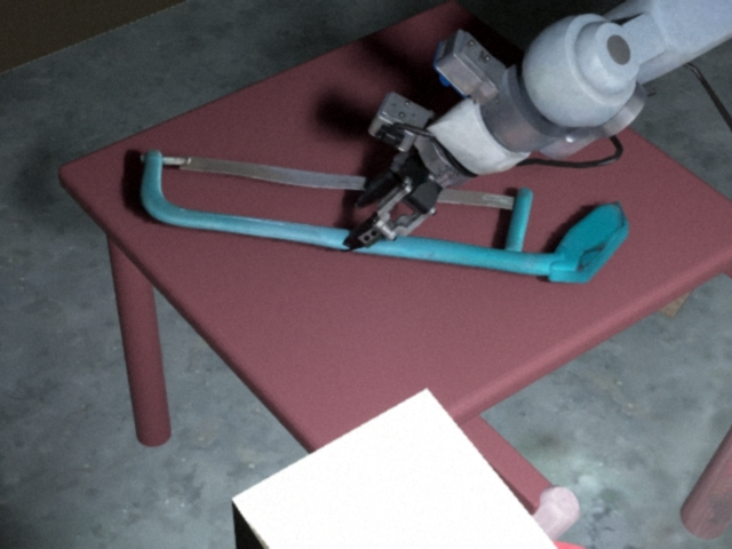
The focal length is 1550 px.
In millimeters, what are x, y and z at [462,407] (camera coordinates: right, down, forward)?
(89, 122, 1419)

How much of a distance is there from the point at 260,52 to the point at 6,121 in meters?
0.428

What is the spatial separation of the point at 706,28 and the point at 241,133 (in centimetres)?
55.2

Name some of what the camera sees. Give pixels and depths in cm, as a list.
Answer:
- teal hacksaw [581,255]: 147.0 cm

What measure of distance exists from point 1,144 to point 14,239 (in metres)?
0.221

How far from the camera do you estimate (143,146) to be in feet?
5.528

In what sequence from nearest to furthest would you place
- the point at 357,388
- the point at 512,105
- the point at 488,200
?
the point at 512,105
the point at 357,388
the point at 488,200

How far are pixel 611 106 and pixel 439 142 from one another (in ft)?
0.541

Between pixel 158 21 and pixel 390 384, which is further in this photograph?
pixel 158 21

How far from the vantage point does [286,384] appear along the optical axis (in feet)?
4.704

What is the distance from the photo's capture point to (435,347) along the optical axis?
146.9cm

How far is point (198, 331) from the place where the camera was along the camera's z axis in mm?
1508

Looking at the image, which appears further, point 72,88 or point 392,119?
point 72,88

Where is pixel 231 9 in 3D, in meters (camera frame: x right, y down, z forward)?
(-0.228, -0.450, 2.635)

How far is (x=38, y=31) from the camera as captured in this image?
8.195ft

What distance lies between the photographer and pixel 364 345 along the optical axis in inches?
57.88

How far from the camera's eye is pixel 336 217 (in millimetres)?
1602

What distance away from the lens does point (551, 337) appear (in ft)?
4.852
